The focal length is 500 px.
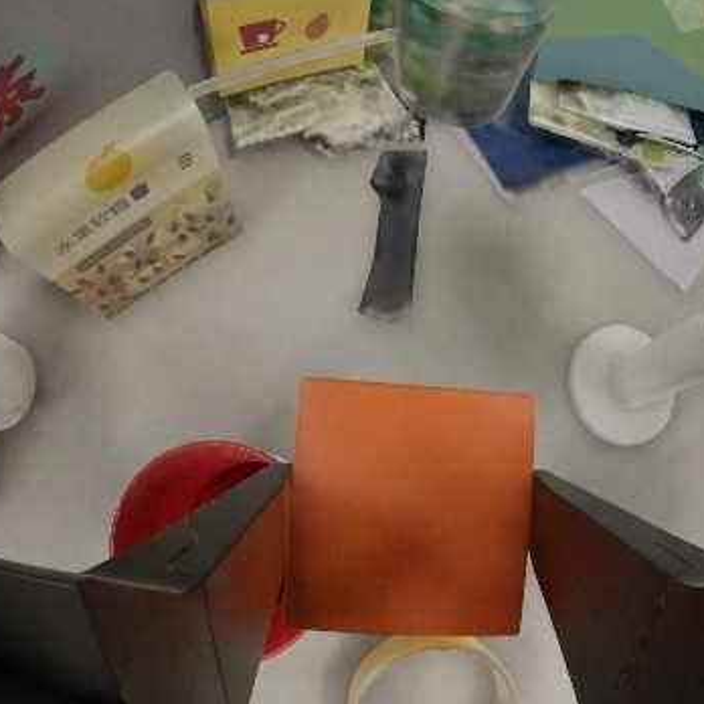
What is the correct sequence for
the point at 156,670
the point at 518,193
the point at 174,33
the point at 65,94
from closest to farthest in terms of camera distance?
the point at 156,670 < the point at 65,94 < the point at 174,33 < the point at 518,193

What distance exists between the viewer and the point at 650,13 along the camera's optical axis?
246 millimetres

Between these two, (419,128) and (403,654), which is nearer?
(403,654)

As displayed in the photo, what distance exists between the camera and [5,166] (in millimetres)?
209

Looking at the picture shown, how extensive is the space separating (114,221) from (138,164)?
0.03 m

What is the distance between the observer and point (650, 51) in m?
0.27

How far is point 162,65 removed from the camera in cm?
24.3

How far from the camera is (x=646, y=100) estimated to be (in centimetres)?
29.4

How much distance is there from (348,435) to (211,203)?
0.619 ft

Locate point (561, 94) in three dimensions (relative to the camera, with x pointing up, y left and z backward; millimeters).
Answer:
(178, -138, -291)

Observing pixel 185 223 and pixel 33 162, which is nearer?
pixel 33 162

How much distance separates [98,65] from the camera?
20.7 cm

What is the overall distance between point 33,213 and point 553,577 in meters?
0.21

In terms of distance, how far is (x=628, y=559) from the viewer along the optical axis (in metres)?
0.06

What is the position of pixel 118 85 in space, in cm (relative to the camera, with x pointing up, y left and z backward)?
(14.9, 12.6, -23.0)

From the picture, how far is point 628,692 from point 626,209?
12.63 inches

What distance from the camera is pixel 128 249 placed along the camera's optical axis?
0.23 meters
